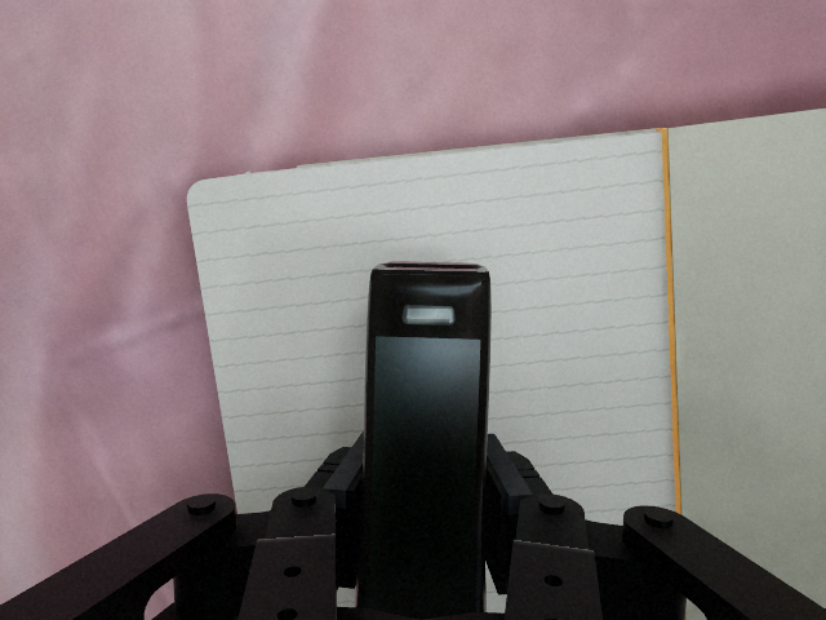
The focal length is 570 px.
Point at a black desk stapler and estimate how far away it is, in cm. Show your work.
Position in the image: (430, 331)
Opposite edges: (364, 439), (487, 442)
Size in pixels = sqrt((487 - 364)^2 + (442 - 439)^2) = 123 px
Physical size: about 2.5 cm
Distance from the camera = focal length * physical size / size in pixels = 570 * 2.5 / 123 = 11.6 cm
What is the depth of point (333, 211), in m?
0.163
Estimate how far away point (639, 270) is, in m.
0.162
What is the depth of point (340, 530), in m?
0.114
